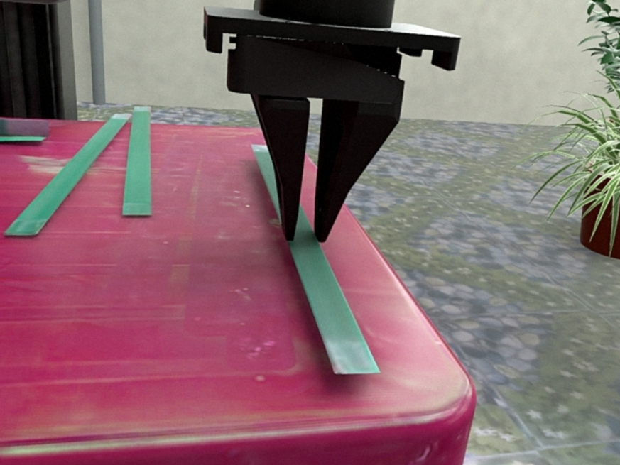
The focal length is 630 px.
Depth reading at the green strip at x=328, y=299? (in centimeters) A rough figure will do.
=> 25 cm
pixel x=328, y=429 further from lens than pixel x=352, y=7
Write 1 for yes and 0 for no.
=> 0
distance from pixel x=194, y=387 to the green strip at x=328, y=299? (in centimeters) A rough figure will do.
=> 7 cm
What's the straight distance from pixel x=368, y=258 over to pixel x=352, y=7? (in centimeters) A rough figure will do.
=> 12 cm
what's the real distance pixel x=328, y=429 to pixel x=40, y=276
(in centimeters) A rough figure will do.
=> 15 cm
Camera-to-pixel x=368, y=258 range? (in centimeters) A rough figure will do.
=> 31 cm
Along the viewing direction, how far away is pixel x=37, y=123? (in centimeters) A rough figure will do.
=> 48 cm
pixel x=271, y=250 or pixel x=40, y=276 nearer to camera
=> pixel x=40, y=276
